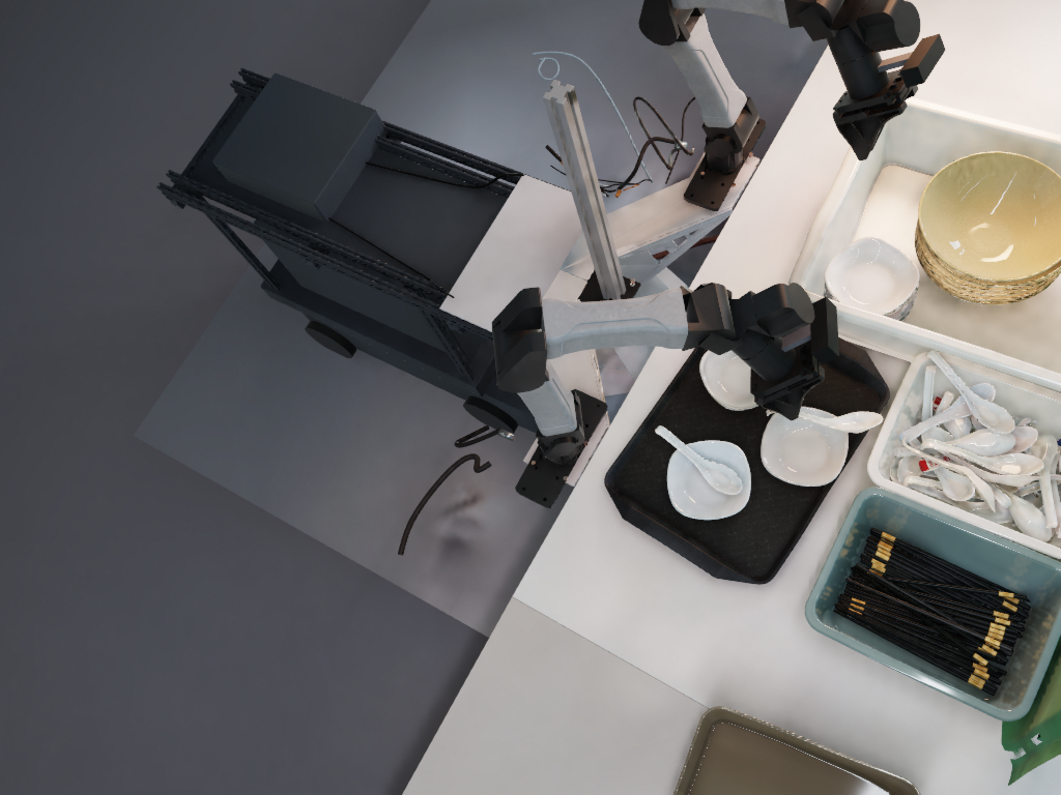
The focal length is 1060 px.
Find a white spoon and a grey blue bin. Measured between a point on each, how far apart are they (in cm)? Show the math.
White spoon: pixel (852, 421), depth ≈ 153.0 cm
Grey blue bin: pixel (1028, 580), depth ≈ 147.2 cm
Difference in the image plane ≈ 31.5 cm
Depth difference = 153.0 − 147.2 = 5.8 cm
Distance = √(difference in the image plane² + depth difference²) = √(31.5² + 5.8²) = 32.0 cm
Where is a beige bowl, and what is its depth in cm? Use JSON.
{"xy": [1014, 203], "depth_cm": 162.4}
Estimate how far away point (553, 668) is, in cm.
160.8
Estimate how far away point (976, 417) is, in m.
1.536
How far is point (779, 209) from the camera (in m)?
1.825
